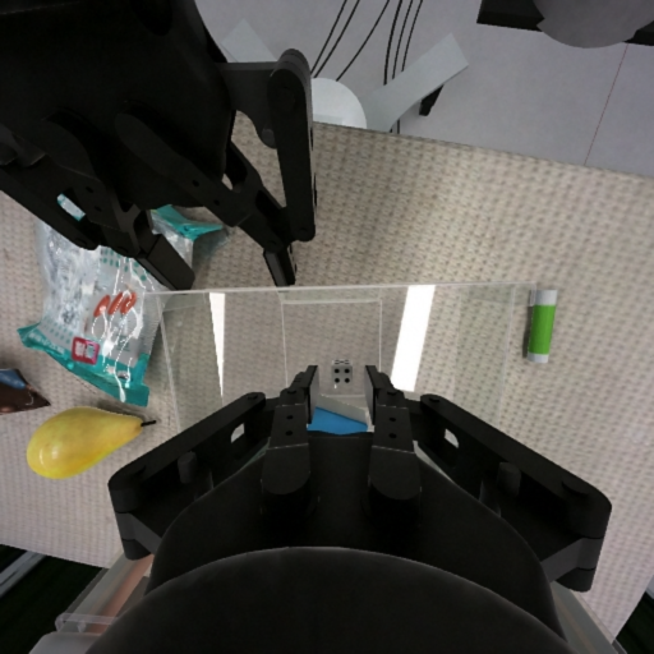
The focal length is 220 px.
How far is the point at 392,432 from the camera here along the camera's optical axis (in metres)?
0.072

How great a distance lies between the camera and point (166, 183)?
0.092 metres

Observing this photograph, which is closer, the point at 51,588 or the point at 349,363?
the point at 349,363

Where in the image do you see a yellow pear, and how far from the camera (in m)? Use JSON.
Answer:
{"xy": [60, 451], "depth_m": 0.221}

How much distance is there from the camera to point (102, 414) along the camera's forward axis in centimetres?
25.5

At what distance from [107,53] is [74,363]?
0.961 feet

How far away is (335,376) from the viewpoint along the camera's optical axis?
162 millimetres

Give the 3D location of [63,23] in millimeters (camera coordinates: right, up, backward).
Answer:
(-68, 78, -57)

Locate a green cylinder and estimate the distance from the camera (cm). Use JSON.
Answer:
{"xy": [542, 335], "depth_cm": 21.3}

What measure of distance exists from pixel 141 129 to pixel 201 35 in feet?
0.108

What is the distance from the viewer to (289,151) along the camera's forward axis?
8.0cm

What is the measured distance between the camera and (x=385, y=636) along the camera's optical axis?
0.058 ft

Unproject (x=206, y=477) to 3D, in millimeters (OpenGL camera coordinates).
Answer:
(-39, -49, -72)

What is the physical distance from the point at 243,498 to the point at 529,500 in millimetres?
79

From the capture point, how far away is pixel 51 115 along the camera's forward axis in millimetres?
70

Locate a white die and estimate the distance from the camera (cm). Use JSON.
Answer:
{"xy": [337, 371], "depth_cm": 16.2}

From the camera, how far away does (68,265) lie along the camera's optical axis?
0.222 metres

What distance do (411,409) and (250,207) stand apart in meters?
0.119

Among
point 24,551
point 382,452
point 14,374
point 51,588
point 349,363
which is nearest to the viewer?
point 382,452

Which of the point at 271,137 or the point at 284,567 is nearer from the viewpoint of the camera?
the point at 284,567
